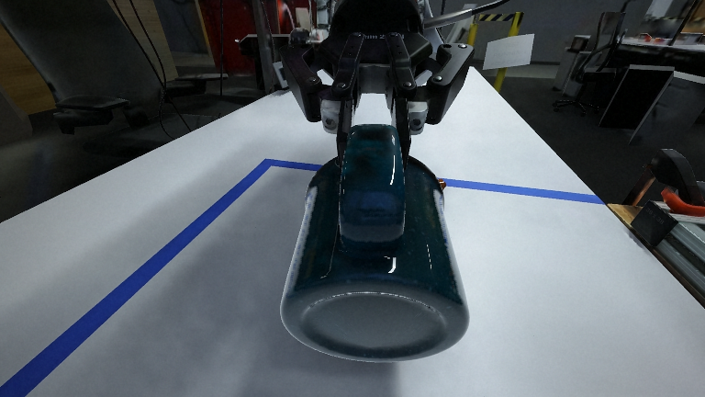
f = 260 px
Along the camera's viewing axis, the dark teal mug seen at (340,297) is 12 cm out.
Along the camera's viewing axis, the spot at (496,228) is 31 cm out.
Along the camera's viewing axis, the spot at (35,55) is 94 cm out.
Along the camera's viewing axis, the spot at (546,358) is 19 cm out.
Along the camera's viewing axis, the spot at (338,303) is 12 cm out.
